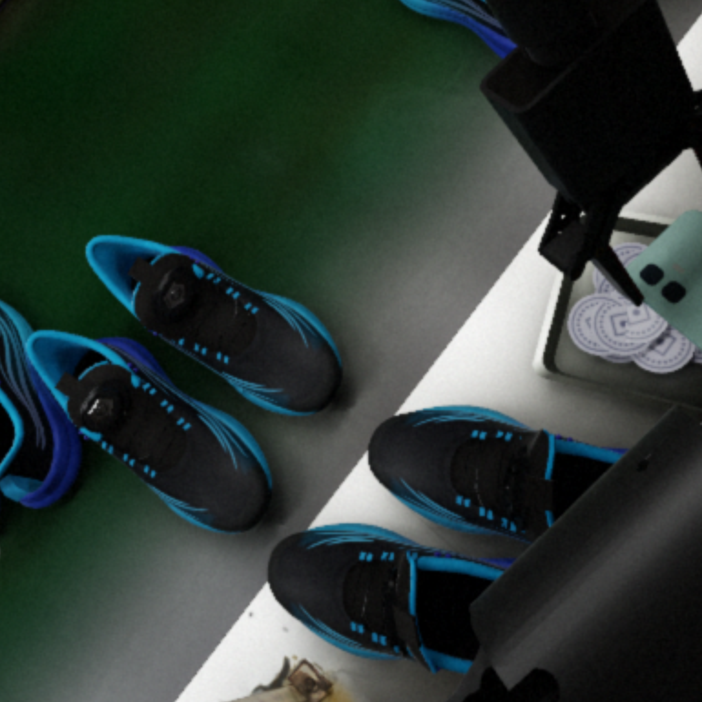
Prompt: So how far away from us is the shoe near (154, 423) in this picture? Reply in plain English.
Response: From the lens, the shoe near (154, 423) is about 0.817 m away.

Prompt: So how far away from us is the spot at (573, 679) in this picture? Reply in plain English.
Response: From the lens, the spot at (573, 679) is about 0.274 m away.

Prompt: So how far away from us is the spot at (8, 617) in this picture? Reply in plain English.
Response: From the lens, the spot at (8, 617) is about 0.915 m away.

Prompt: So how far away from us is the spot at (557, 57) in this picture? Reply in plain English.
Response: From the lens, the spot at (557, 57) is about 0.468 m away.

Prompt: So how far away from us is the spot at (473, 653) in this picture? Reply in plain English.
Response: From the lens, the spot at (473, 653) is about 0.747 m away.

Prompt: So how far away from us is the spot at (624, 6) in this picture? Reply in plain English.
Response: From the lens, the spot at (624, 6) is about 0.467 m away.

Prompt: Depth reading at the spot at (639, 132)? Reply in plain English.
Response: From the viewpoint of this photo, the spot at (639, 132) is 0.520 m away.

Prompt: Please report the distance between the lens and the spot at (549, 489). Reply in plain English.
Response: From the viewpoint of this photo, the spot at (549, 489) is 0.627 m away.

